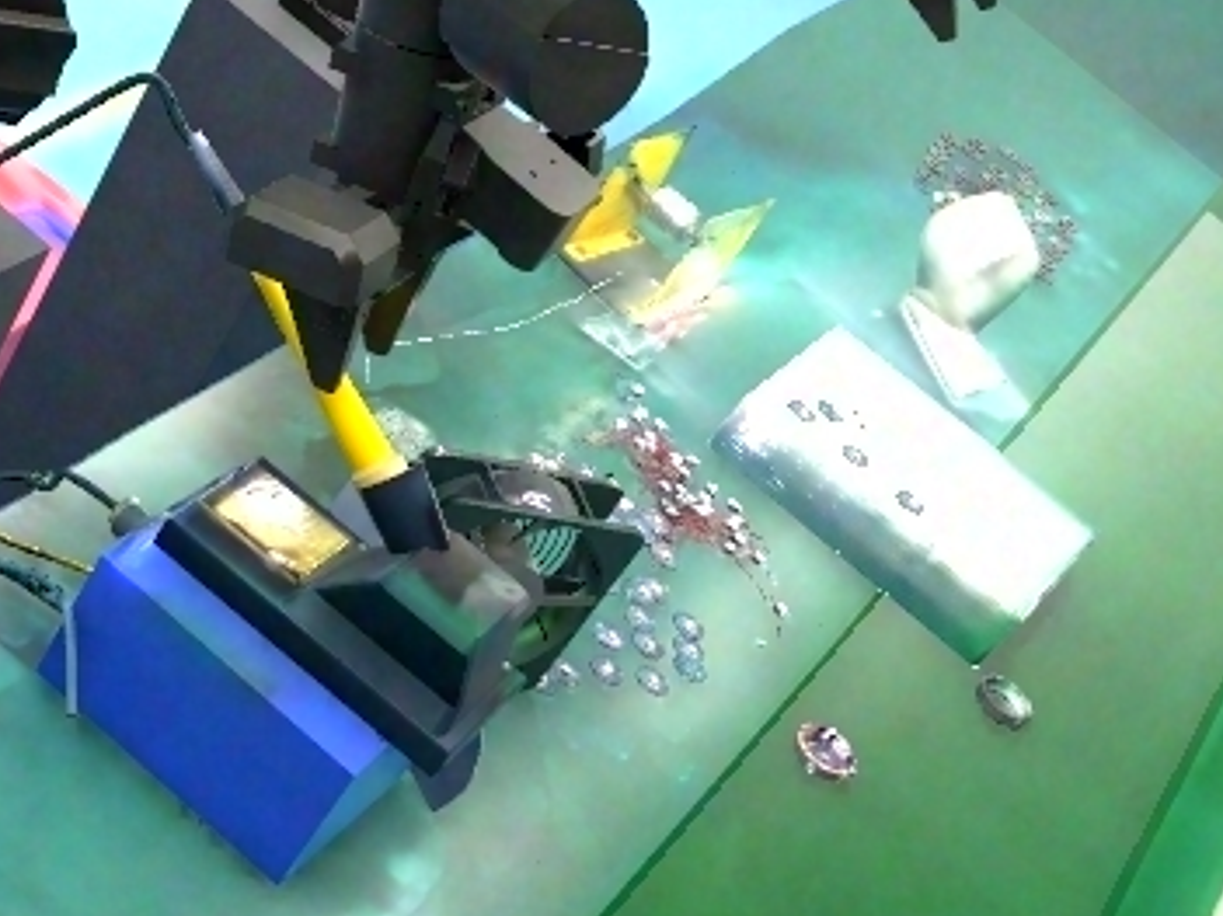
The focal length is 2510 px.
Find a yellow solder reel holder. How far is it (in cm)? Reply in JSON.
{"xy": [597, 259], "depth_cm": 170.1}
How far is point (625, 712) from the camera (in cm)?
137.8
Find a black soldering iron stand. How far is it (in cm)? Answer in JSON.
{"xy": [311, 579], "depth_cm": 113.4}
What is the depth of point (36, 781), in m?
1.13
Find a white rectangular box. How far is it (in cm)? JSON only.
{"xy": [1012, 562], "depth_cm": 162.3}
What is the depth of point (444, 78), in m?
1.00
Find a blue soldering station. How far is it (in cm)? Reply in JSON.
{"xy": [297, 788], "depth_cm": 111.7}
